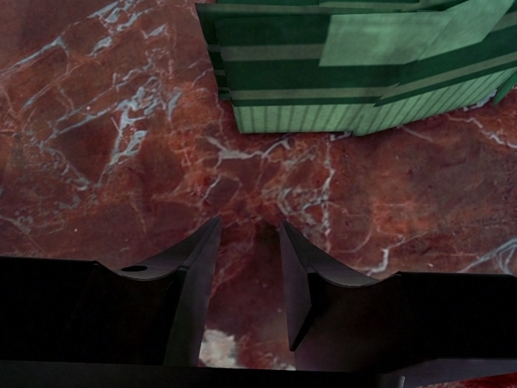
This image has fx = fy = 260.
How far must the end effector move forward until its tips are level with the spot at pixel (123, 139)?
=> Roughly 47 mm
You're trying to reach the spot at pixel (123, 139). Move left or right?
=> Left
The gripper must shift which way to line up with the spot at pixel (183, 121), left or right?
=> Left
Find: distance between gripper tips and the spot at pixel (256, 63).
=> Roughly 76 mm
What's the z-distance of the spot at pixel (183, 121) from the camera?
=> Roughly 166 mm
